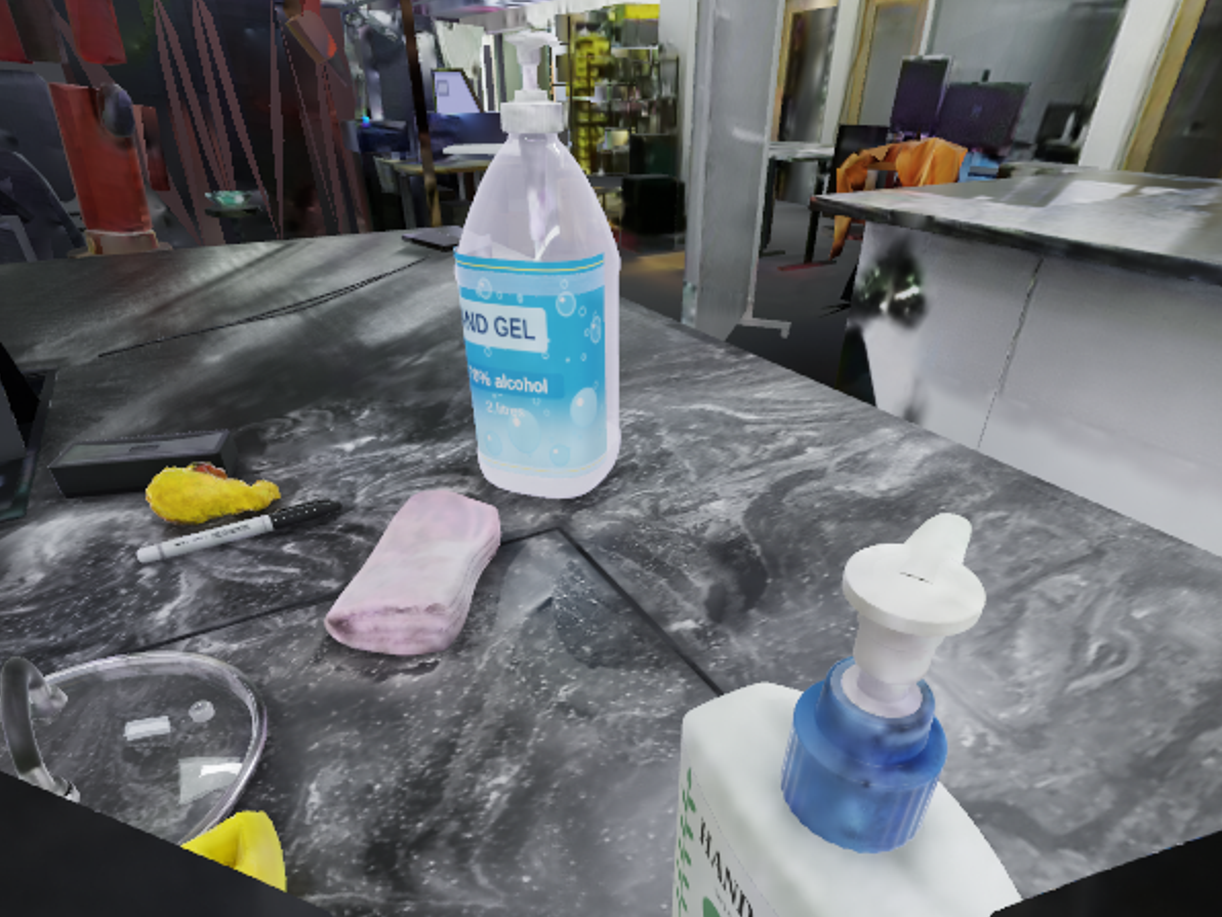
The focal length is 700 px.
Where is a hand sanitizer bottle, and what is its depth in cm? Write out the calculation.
Pixel: (513, 230)
Edge pixels: (534, 133), (538, 496)
Apparent size = √((538 - 534)² + (496 - 133)²) = 363 px
Real size ≈ 24.5 cm
Distance from the camera = focal length · real size / apparent size = 700 · 24.5 / 363 = 47.2 cm
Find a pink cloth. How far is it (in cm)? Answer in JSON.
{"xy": [433, 565], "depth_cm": 43.2}
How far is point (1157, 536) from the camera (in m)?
0.518
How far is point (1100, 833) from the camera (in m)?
0.312
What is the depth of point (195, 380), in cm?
77.6
